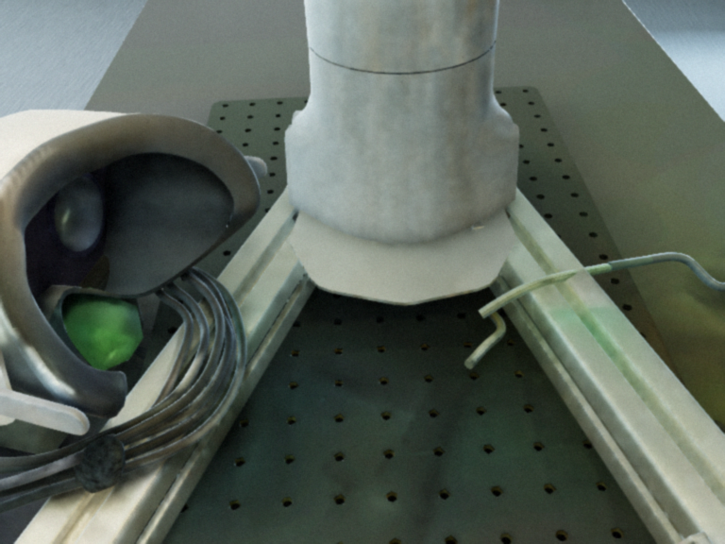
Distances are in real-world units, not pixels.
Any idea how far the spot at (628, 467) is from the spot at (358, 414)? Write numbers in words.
Fourteen centimetres.
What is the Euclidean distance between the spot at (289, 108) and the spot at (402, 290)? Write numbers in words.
Thirty-three centimetres.
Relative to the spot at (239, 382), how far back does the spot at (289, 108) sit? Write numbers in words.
Thirty-two centimetres.
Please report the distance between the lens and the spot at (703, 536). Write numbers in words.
Thirty centimetres.
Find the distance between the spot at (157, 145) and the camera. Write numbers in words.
Thirty-nine centimetres.
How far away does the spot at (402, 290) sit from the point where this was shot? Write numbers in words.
Forty-two centimetres.
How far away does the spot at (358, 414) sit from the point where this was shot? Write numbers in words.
Forty-one centimetres.
